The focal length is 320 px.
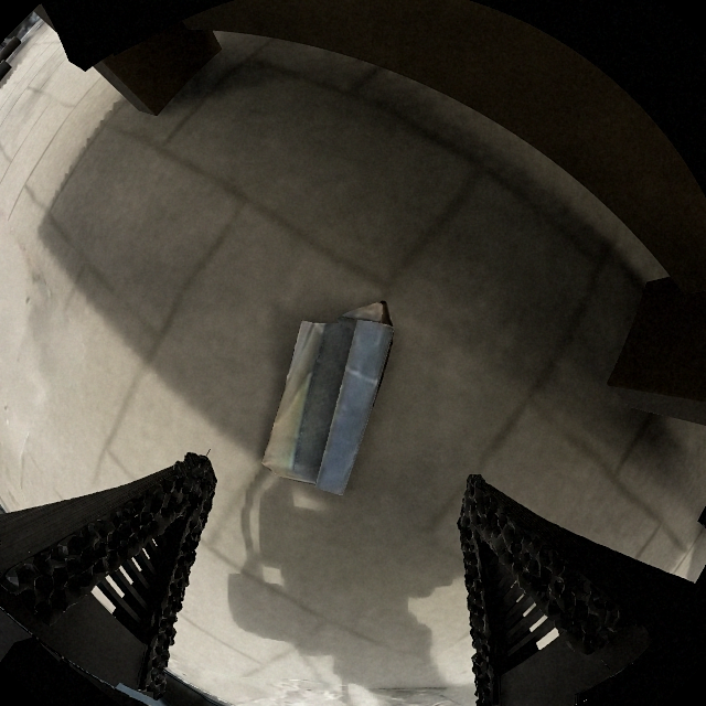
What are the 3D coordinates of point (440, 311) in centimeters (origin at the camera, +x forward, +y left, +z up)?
(18.3, -5.1, 2.4)

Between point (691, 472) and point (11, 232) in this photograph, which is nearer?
point (691, 472)

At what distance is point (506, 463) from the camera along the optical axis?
18.1 cm

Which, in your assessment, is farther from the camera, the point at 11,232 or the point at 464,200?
the point at 11,232

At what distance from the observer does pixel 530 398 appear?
18.0 cm

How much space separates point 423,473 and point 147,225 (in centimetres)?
25.8

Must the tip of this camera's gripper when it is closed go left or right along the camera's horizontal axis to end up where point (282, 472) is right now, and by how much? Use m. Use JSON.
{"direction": "left", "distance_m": 0.038}

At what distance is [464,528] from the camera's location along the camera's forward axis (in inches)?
3.46

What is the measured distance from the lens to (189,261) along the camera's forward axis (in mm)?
191

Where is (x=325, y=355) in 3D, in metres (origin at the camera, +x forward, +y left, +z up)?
(0.185, 0.016, -0.002)

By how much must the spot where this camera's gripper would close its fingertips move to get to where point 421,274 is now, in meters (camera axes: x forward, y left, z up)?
(0.088, -0.046, 0.088)

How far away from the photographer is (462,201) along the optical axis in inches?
7.10

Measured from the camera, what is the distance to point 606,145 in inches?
3.71

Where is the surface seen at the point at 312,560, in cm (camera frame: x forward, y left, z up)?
(19.0, 2.8, -14.3)

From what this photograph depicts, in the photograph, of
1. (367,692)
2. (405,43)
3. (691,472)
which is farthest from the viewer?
(367,692)

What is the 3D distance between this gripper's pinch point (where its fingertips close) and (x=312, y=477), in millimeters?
100

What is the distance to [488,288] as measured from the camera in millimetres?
181

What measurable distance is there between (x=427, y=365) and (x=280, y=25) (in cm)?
23.7

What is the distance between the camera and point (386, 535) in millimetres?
186

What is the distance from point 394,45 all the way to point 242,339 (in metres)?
0.192

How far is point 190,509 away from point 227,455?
119 mm

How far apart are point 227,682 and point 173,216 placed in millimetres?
454

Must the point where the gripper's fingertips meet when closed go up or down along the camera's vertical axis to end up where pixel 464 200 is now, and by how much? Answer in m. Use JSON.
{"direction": "up", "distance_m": 0.139}

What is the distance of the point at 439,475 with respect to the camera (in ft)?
0.603

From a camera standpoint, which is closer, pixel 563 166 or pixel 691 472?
pixel 563 166

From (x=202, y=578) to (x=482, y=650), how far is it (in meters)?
0.233

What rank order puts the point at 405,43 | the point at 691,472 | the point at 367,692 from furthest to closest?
the point at 367,692
the point at 691,472
the point at 405,43
